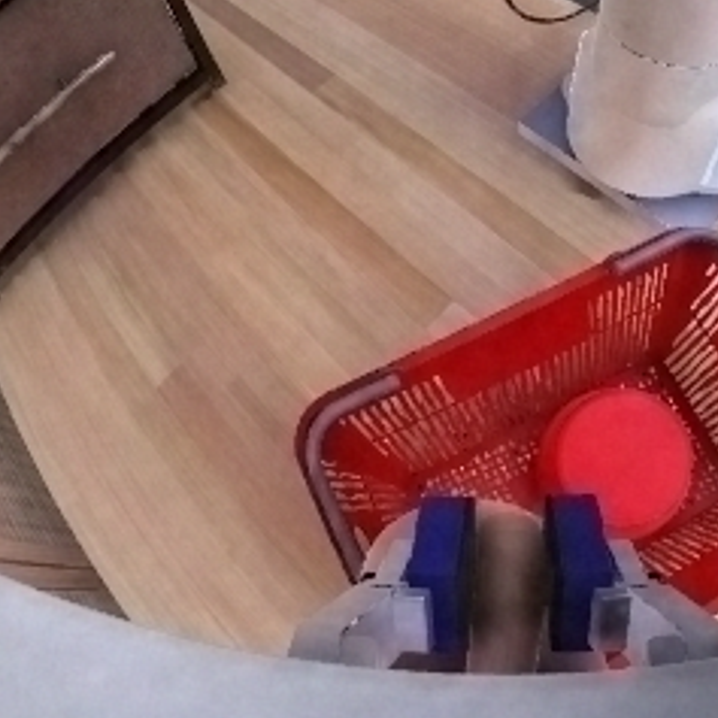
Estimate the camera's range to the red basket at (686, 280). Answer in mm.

approximately 337 mm

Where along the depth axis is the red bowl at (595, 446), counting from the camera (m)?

approximately 0.370 m

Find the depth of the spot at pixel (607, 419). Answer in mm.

approximately 373 mm

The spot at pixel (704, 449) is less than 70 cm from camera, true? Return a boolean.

true

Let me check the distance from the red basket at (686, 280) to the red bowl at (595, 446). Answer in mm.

approximately 126 mm

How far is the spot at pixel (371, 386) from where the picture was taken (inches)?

approximately 12.6 in

